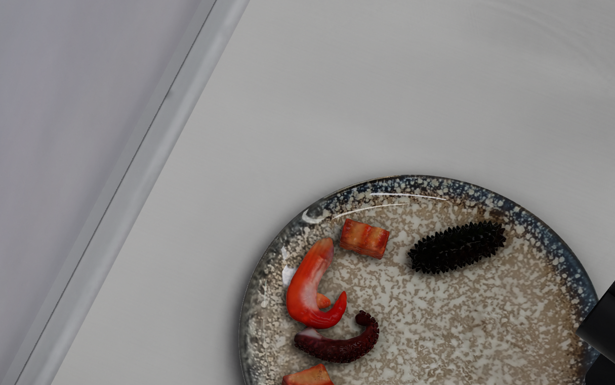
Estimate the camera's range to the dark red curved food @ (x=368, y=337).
182 centimeters

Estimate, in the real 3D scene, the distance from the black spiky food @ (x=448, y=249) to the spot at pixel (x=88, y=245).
28 centimeters

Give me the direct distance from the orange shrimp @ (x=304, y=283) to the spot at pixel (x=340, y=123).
16 centimeters

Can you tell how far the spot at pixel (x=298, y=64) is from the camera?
196 centimeters

